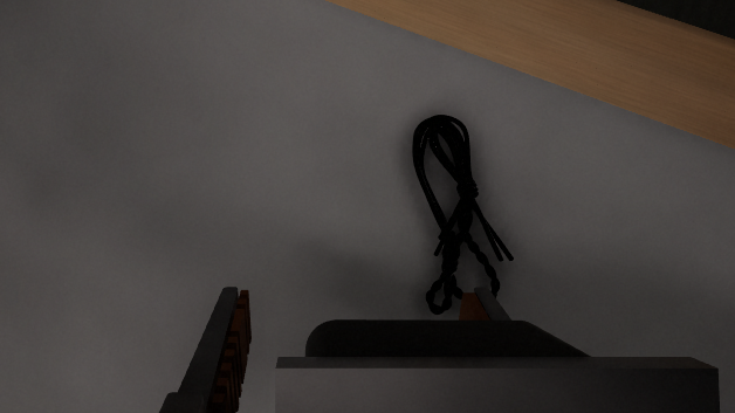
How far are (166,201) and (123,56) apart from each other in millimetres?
63

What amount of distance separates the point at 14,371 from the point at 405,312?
15.6cm

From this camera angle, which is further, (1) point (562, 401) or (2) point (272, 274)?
(2) point (272, 274)

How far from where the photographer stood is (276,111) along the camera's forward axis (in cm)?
17.0

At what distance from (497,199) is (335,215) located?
6.0 cm

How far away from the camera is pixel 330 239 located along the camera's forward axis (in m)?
0.17

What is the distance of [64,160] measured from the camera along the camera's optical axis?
16.8 cm

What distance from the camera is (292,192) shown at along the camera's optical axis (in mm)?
169

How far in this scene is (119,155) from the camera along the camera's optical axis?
0.17 meters

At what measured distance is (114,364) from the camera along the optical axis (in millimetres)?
166

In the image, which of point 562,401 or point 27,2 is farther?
point 27,2

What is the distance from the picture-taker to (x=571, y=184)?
0.561ft

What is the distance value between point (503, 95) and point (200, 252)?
129 mm

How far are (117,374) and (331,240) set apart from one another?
99 mm

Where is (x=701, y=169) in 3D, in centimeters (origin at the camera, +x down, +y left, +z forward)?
(-1.4, -11.4, 17.2)

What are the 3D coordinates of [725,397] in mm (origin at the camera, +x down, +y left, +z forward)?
(63, -117, 170)

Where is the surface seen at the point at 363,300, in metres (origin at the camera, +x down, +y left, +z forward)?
(0.034, 0.003, 0.169)

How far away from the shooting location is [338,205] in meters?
0.17

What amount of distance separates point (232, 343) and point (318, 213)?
0.08m

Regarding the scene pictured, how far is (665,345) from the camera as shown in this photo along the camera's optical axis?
0.17 meters
